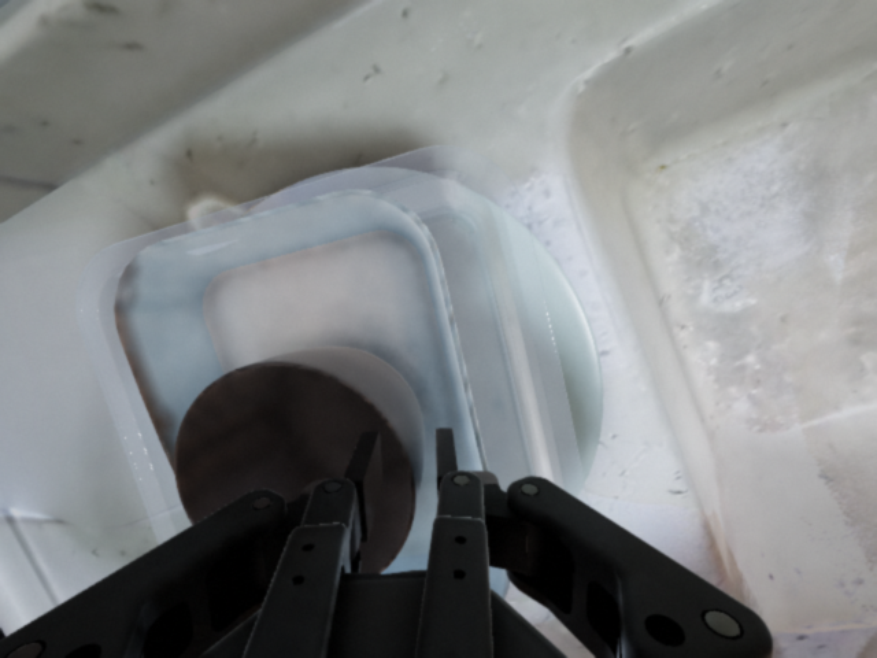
<question>How much higher or lower than the tool line is the spot at pixel (263, 6), as seen by the wrist camera? Reply in plain English.</question>
<answer>The spot at pixel (263, 6) is 0.196m up.</answer>
<question>The gripper should point straight at the spot at pixel (633, 80). How far must it move in each in-plane direction? Reply in plain English.</question>
<answer>Move 0.118m right and 0.171m up.</answer>
<question>Tell me how the hand must move, in its own frame, to be at the spot at pixel (700, 520). Reply in plain English.</question>
<answer>It's 0.167m right, 0.075m down and 0.062m forward.</answer>
<question>Distance the end effector must still advance to draw even with the spot at pixel (633, 80)? Reply in plain English.</question>
<answer>Something like 0.086m.</answer>
